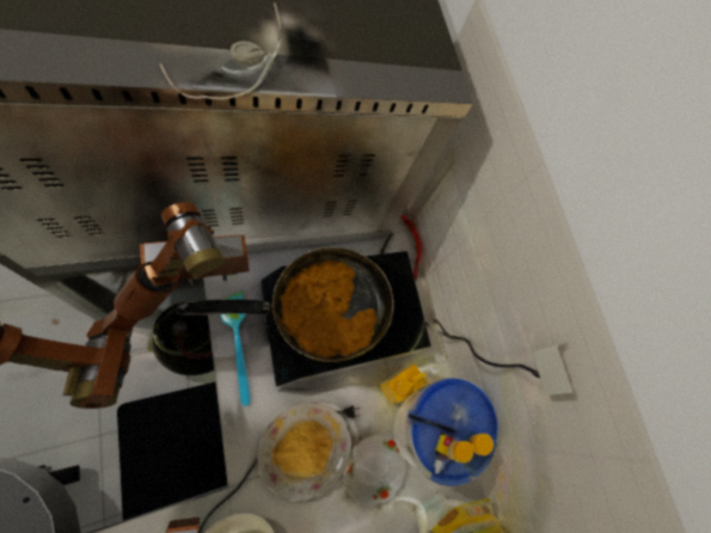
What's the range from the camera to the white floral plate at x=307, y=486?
around 38.8in

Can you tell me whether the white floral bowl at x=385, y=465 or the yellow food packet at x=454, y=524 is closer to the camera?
the yellow food packet

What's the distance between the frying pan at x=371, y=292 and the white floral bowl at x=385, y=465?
around 17.1in

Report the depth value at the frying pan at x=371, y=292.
around 40.8in

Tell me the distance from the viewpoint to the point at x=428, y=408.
around 36.2in

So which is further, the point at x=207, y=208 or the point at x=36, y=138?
the point at x=207, y=208

